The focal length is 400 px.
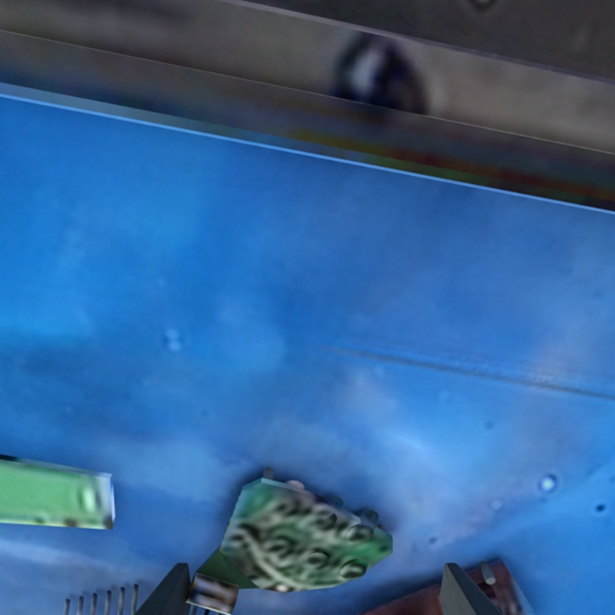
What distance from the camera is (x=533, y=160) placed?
1.66 inches

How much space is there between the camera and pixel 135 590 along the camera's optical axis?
126 mm

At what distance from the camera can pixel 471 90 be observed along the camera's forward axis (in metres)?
0.044

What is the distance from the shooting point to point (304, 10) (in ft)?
0.222

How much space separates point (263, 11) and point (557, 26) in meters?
0.060

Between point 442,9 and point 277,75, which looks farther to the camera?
point 442,9

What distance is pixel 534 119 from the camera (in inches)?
1.76

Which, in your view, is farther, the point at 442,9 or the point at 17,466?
the point at 17,466

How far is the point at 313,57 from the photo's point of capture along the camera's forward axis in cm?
4.3

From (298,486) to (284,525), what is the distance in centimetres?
1.1

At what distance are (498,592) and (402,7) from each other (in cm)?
15.7

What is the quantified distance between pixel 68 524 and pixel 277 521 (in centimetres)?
5.4

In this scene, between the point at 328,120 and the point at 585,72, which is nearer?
the point at 328,120

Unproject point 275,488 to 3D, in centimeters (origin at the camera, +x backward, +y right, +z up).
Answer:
(-10.5, -0.8, -4.8)

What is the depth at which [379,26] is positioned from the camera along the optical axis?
0.225ft

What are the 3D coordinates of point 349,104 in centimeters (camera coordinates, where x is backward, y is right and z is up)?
(-4.0, 0.4, 2.1)

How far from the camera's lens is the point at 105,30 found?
0.137 feet
